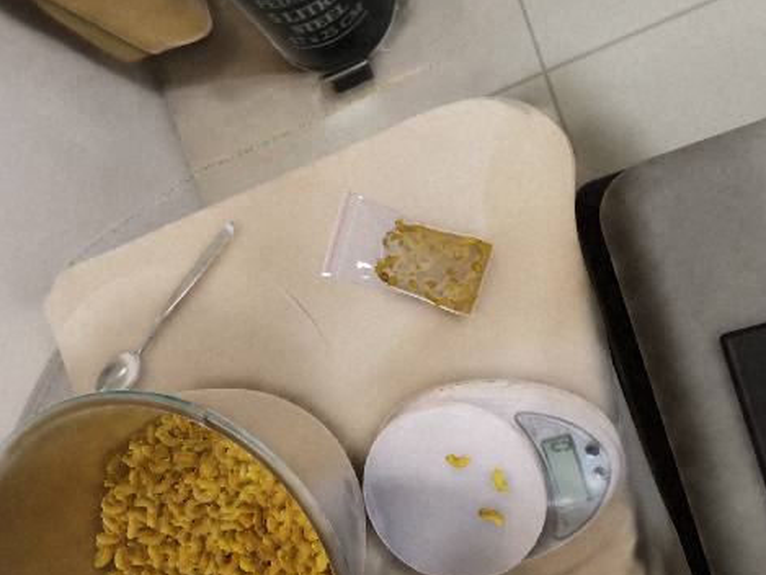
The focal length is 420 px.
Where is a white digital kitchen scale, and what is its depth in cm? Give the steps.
Location: (428, 517)
Edge pixels: (372, 523), (606, 416)
Apparent size = sqrt((606 - 372)^2 + (523 - 416)^2) = 257 px
Actual size: about 15.6 cm
Depth = focal length * actual size / apparent size = 420 * 15.6 / 257 = 25.5 cm
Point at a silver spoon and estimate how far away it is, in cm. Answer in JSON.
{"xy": [113, 373], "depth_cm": 32.2}
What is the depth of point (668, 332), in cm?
31.5
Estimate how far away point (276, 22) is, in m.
0.425
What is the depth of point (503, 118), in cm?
26.2
